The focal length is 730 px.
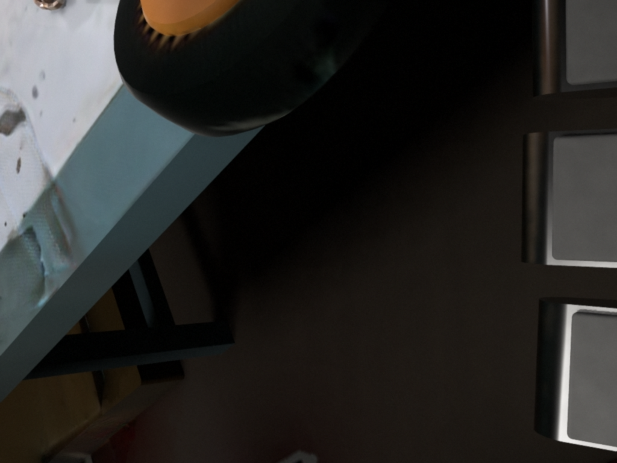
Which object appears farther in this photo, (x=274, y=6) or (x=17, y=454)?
(x=17, y=454)

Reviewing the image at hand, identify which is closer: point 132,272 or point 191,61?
point 191,61

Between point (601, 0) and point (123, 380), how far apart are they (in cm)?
76.1

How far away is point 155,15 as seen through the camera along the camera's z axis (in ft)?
0.492

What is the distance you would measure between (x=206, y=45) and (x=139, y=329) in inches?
23.90

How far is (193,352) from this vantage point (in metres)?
0.756

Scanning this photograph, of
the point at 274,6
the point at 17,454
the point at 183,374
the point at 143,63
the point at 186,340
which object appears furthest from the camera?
the point at 17,454

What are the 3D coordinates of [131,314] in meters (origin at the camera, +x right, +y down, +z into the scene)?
(-0.205, 0.096, 0.841)

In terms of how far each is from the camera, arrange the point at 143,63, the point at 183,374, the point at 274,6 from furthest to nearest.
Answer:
the point at 183,374 > the point at 143,63 > the point at 274,6

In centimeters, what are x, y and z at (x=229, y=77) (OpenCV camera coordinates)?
(-1.4, -2.8, 13.4)

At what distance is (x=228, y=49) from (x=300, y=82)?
1.5 cm

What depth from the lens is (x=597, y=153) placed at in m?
0.149

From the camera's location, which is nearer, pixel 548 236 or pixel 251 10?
pixel 251 10

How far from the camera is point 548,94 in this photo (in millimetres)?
154

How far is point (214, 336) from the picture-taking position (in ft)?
2.535

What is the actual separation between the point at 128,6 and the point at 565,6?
96 mm

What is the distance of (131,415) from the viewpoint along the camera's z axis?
0.897 m

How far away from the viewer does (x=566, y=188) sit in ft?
0.499

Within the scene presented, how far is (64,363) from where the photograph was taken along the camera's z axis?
0.640 m

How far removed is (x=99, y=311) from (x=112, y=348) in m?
0.192

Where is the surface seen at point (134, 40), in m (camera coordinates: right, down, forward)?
(-0.038, -0.041, 0.158)

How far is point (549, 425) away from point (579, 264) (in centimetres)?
3.5

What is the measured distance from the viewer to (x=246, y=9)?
0.134 meters
